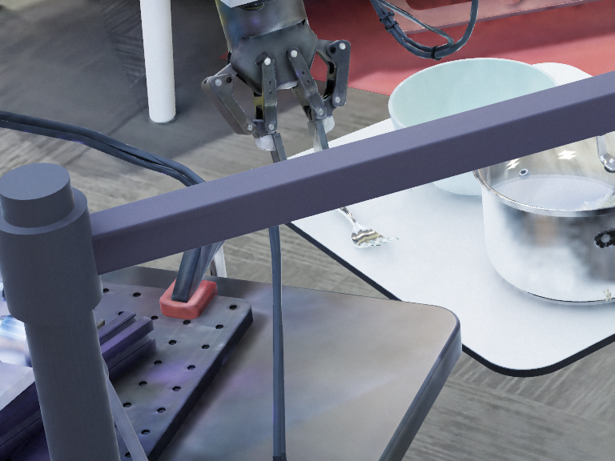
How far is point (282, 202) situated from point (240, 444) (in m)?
0.447

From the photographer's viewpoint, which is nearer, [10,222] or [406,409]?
[10,222]

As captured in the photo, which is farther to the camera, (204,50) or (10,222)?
(204,50)

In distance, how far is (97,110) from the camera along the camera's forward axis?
3634 millimetres

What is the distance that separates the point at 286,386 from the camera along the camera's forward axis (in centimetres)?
160.6

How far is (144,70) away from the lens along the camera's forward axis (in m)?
3.740

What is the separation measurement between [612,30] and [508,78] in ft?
5.331

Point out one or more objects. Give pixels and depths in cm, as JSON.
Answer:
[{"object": "silver pot", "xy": [548, 269], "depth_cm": 187.5}, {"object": "silver utensil", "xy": [370, 239], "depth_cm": 201.1}]

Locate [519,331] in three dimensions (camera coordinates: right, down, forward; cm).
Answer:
(16.8, 8.0, 187.6)

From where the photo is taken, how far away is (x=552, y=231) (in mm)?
1854

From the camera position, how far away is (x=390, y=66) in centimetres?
366.7

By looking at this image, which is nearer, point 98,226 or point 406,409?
point 98,226

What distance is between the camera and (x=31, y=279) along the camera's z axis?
3.600 feet

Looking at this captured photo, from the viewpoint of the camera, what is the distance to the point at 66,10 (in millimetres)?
3958

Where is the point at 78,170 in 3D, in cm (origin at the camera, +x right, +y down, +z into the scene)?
(-33.7, -8.9, 347.8)

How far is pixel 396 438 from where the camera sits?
60.90 inches

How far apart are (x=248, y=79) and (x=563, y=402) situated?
0.933 metres

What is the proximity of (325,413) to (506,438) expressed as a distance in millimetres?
1259
